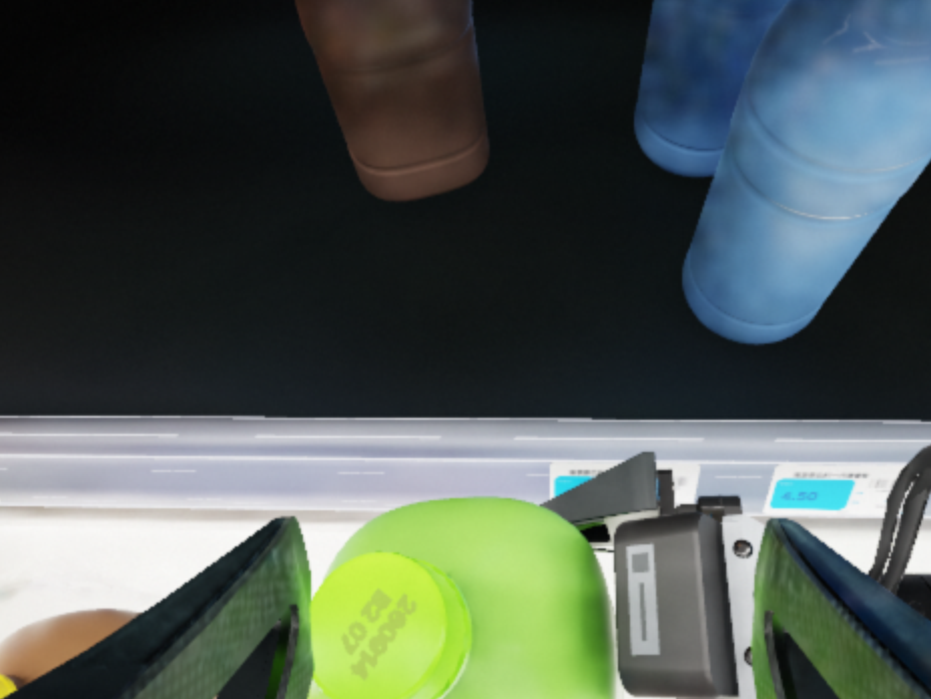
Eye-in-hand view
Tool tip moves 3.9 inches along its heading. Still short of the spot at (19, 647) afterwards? yes
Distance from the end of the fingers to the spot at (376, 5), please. approx 312 millimeters
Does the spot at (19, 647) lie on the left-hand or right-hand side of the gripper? From what I can see, left.
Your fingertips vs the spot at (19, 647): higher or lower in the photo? In the photo, the fingertips appear higher than the spot at (19, 647).
